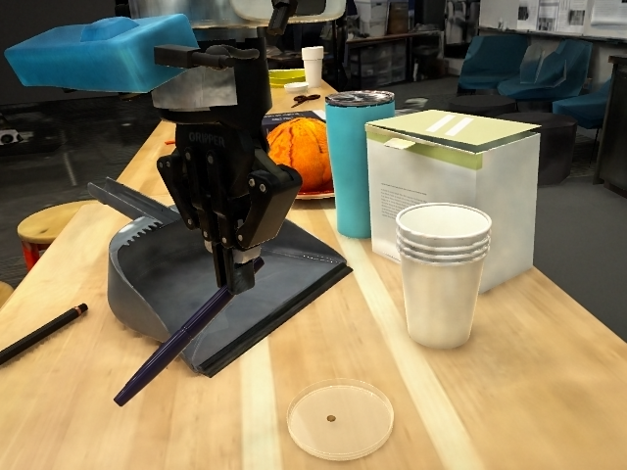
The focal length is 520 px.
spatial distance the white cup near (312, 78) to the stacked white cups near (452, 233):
65 inches
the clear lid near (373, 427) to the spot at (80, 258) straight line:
19 inches
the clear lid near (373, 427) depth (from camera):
15 inches
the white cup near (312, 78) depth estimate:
80 inches
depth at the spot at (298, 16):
12 inches
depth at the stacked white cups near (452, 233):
19 inches
